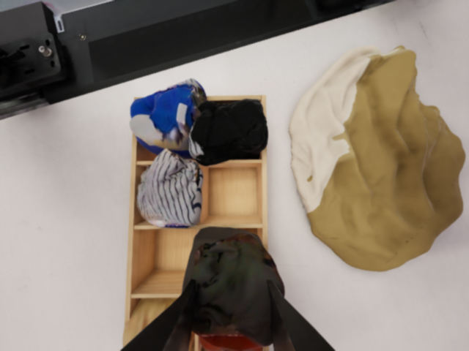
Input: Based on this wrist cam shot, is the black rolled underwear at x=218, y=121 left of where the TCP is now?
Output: yes
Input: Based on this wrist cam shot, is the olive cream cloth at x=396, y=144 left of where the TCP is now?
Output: no
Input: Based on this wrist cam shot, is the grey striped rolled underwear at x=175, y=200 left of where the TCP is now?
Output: yes
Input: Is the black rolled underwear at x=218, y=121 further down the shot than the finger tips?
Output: No.
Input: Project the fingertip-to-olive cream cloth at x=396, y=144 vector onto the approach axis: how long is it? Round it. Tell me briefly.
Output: 6 centimetres forward.
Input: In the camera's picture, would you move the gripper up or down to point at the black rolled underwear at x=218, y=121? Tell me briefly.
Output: Move up in the image.
